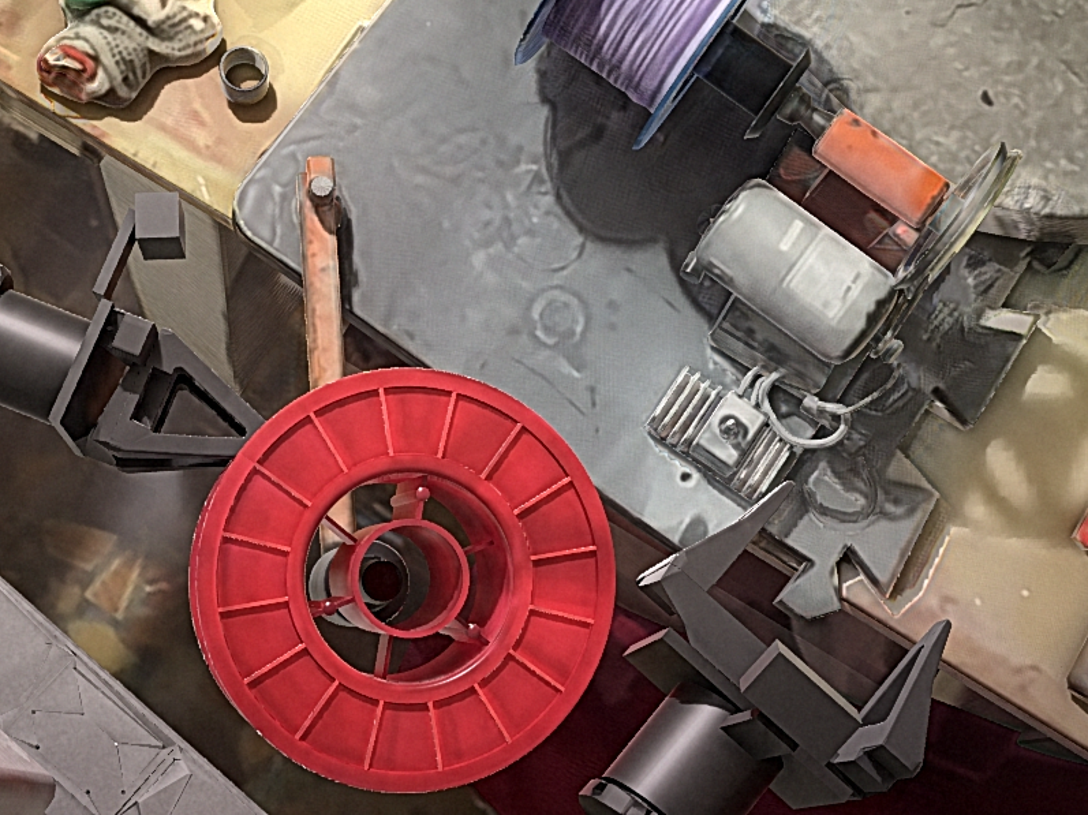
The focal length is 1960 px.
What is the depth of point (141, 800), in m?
1.74
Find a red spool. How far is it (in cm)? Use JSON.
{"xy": [369, 426], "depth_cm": 92.0}
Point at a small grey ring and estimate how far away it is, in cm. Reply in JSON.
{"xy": [240, 56], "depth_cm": 131.3}
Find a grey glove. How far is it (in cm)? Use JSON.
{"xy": [123, 8], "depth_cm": 128.8}
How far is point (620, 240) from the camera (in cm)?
128.6
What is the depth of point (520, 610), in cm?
92.4
